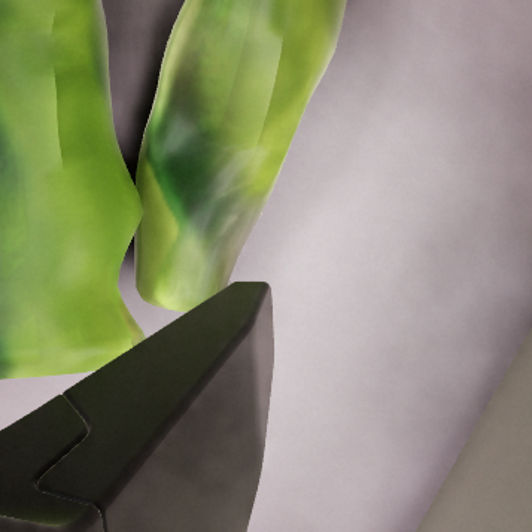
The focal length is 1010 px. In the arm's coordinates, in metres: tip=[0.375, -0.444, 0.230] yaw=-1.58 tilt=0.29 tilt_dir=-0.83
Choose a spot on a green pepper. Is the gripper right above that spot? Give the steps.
Green pepper: pixel (55, 207)
Going straight down, the gripper lands at: (295, 149)
Error right in the image ≈ -0.053 m
Error up in the image ≈ -0.005 m
Image right, in the arm's axes = (cos(yaw), sin(yaw)) = (cos(-1.58), sin(-1.58)) = (-0.009, -1.000)
Image up, in the arm's axes = (-sin(yaw), cos(yaw)) = (1.000, -0.009)
Move = error right × image right + error up × image up = -0.053 × (-0.009, -1.000) + (-0.005) × (1.000, -0.009) = (-0.005, 0.053) m
Target = tip + move = (0.375, -0.444) + (-0.005, 0.053) = (0.370, -0.391) m
Length of the move = √((-0.005)² + 0.053²) = 0.053 m
Lined up (within 0.02 m)? 0.053 ≥ 0.02, so no
